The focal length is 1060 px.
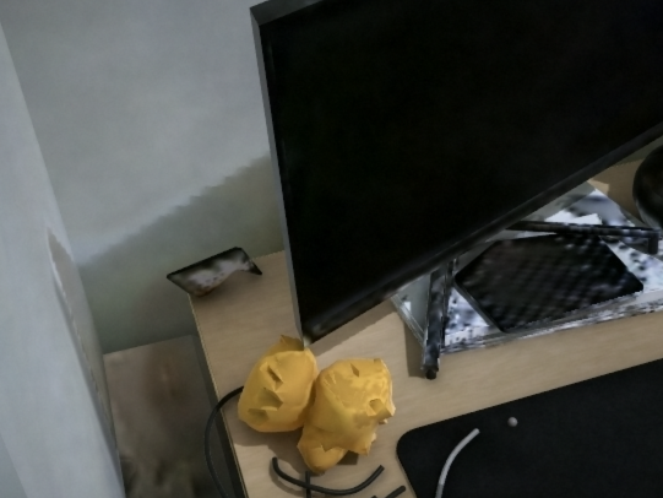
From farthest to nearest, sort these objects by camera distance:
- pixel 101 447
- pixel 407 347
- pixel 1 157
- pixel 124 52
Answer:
1. pixel 124 52
2. pixel 407 347
3. pixel 101 447
4. pixel 1 157

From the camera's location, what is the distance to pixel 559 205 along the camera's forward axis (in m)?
1.256

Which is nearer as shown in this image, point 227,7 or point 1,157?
point 1,157

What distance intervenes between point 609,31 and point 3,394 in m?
0.687

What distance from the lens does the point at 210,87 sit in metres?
1.231

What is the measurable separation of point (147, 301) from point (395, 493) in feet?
1.808

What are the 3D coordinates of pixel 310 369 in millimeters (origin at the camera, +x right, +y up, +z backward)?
(-19, -110, -967)

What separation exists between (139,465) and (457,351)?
0.394 metres

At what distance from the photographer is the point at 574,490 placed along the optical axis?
927 mm

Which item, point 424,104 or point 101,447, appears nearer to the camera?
point 424,104

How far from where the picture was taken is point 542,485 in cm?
93.5

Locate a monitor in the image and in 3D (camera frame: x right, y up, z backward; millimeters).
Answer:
[395,195], at (57, 47, -942)

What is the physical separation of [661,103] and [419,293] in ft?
1.065

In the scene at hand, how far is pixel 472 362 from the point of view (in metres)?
1.075

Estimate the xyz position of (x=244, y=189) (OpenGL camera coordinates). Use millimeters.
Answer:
(-108, 74, -1321)

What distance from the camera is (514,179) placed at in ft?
3.395

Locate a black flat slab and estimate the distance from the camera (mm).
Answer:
[580,279], 1107 mm

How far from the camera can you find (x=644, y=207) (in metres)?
1.199

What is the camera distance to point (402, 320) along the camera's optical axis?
113.8cm
